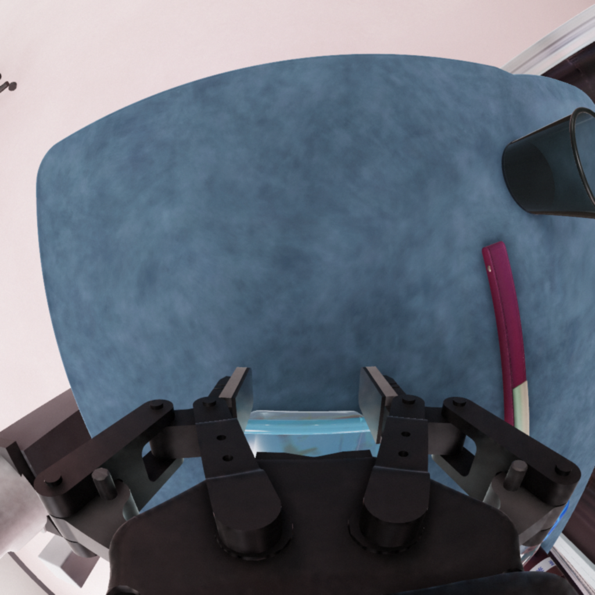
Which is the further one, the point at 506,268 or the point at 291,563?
the point at 506,268

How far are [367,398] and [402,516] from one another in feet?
0.288

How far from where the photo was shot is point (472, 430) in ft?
0.238

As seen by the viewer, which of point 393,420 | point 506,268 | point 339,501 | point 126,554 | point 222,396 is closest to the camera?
point 126,554

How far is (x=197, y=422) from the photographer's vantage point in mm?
81

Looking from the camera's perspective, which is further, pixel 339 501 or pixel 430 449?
pixel 430 449

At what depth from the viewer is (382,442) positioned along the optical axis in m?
0.064

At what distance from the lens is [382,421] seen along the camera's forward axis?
10.3cm

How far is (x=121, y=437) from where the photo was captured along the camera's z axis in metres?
0.066

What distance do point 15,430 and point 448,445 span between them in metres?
0.594

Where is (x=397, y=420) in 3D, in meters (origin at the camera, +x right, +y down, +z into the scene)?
(0.028, 0.035, 0.074)

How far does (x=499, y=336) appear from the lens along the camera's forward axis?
0.694 ft

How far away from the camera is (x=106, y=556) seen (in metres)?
0.036

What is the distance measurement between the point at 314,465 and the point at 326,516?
0.059 feet

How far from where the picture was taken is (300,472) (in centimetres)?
6.1

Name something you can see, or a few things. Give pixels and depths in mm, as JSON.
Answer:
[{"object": "clear plastic box", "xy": [311, 414], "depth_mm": 209}]

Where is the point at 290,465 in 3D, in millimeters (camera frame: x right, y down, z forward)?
(-2, 42, 64)

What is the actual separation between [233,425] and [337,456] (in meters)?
0.029
